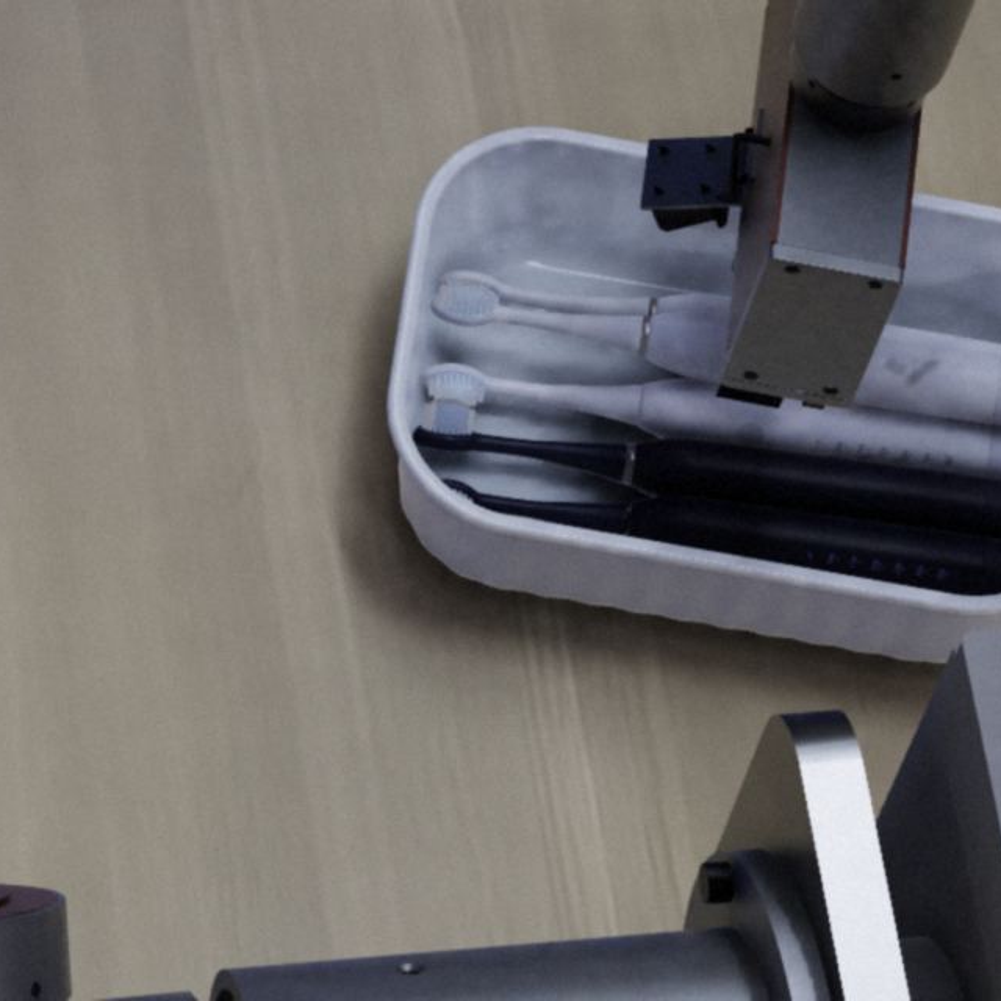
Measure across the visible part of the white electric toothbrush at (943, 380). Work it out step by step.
True size ≈ 2.4 cm
Endpoints: (938, 415), (948, 347)
Size in pixels = √((948 − 938)² + (415 − 347)²) = 69 px
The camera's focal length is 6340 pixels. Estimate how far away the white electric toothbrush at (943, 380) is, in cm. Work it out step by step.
Depth = focal length × true size ÷ size in pixels = 6340 × 2.4 ÷ 69 = 220.5 cm
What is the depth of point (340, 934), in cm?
211.3
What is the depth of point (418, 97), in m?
2.27
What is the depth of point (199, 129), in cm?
225.5
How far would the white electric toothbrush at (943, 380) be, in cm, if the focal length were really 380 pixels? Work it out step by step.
Depth = focal length × true size ÷ size in pixels = 380 × 2.4 ÷ 69 = 13.2 cm
